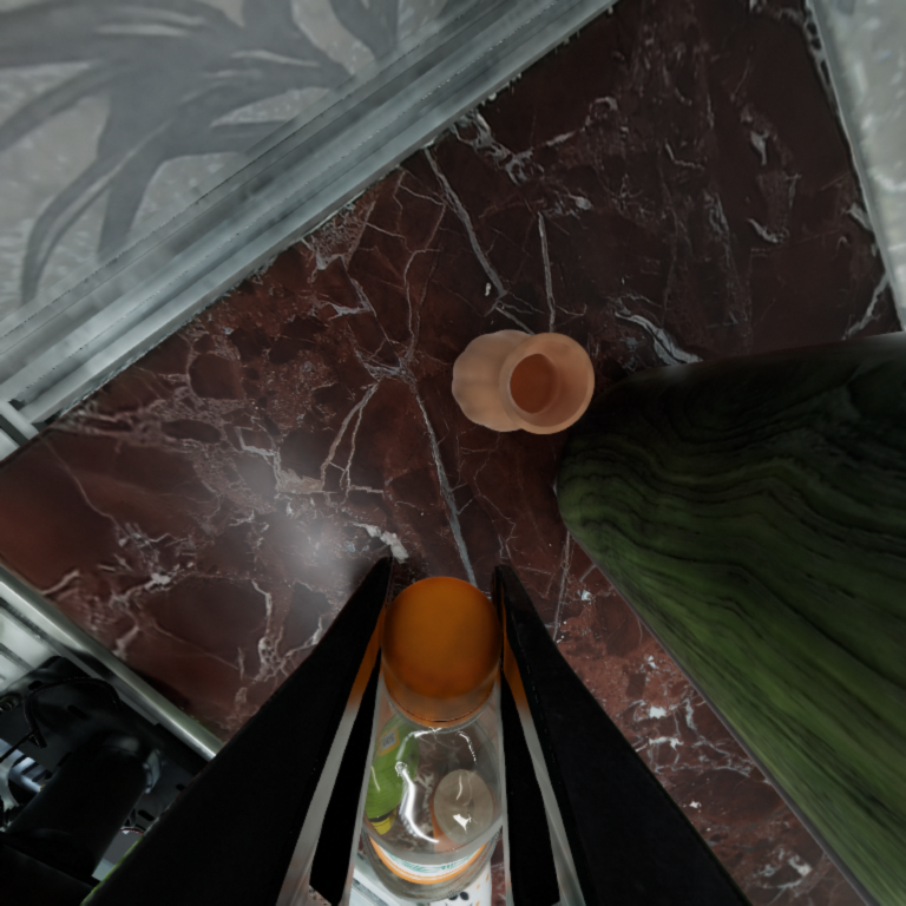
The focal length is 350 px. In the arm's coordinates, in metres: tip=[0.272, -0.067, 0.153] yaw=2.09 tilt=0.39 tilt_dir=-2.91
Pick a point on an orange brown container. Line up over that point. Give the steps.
Orange brown container: at (542, 383)
Going straight down, the gripper lands at: (422, 450)
Error right in the image ≈ 0.074 m
Error up in the image ≈ 0.055 m
Image right, in the arm's axes = (cos(yaw), sin(yaw)) = (cos(2.09), sin(2.09)) = (-0.496, 0.868)
Image up, in the arm's axes = (-sin(yaw), cos(yaw)) = (-0.868, -0.496)
Move = error right × image right + error up × image up = 0.074 × (-0.496, 0.868) + 0.055 × (-0.868, -0.496) = (-0.084, 0.037) m
New position = tip + move = (0.272, -0.067) + (-0.084, 0.037) = (0.188, -0.030) m
Length of the move = √((-0.084)² + 0.037²) = 0.092 m
Lined up before the move (within 0.02 m)? 0.092 ≥ 0.02, so no
